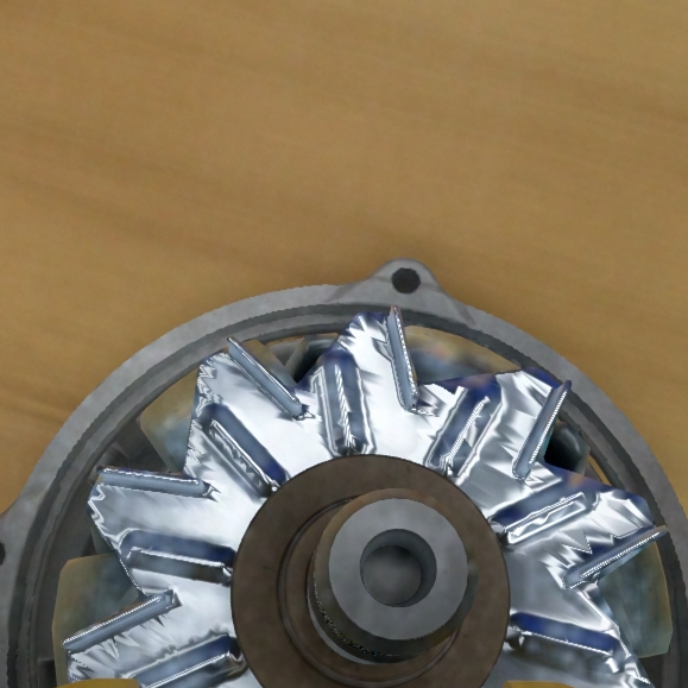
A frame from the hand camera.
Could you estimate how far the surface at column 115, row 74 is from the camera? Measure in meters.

~0.221 meters

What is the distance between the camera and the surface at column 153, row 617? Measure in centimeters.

~12.0 centimeters

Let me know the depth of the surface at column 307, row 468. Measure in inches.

~4.9 inches

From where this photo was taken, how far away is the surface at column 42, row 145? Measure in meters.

~0.223 meters

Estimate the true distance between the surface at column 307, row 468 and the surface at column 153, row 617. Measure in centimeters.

~2.9 centimeters

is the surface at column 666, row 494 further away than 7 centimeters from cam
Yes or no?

Yes

